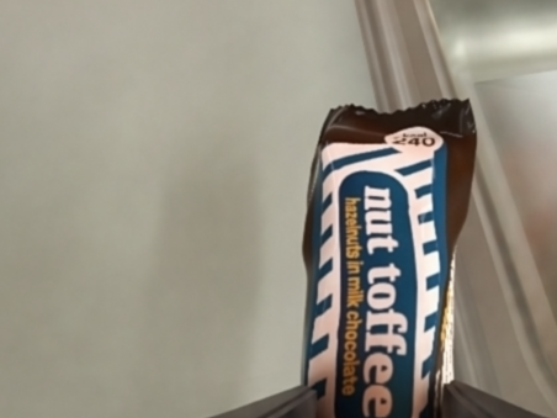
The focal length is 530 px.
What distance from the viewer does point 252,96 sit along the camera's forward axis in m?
0.244

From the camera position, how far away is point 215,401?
7.42 inches

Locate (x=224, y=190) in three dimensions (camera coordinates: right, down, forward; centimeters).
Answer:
(-1.9, -0.9, 22.4)

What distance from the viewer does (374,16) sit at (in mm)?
250

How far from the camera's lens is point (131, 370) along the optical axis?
0.199m

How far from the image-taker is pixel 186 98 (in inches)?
9.87

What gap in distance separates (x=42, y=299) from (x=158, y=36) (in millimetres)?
131

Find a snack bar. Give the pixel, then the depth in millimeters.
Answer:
[390,374], 79 millimeters

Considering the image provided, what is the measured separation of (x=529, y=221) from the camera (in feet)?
0.990

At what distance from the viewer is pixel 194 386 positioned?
19.2 centimetres

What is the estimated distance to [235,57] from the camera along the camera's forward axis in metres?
0.257

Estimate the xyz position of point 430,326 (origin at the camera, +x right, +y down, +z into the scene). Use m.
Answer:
(0.025, 0.018, 0.083)
